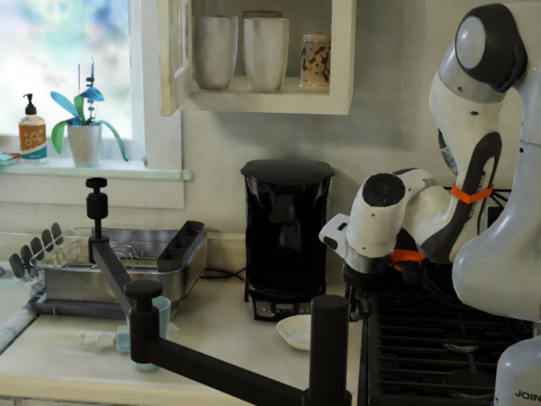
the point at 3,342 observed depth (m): 1.8
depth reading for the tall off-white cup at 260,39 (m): 1.8
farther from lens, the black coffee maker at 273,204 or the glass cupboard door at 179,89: black coffee maker
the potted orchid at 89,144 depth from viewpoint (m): 2.2
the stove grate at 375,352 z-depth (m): 1.7
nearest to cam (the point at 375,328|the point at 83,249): point at 375,328
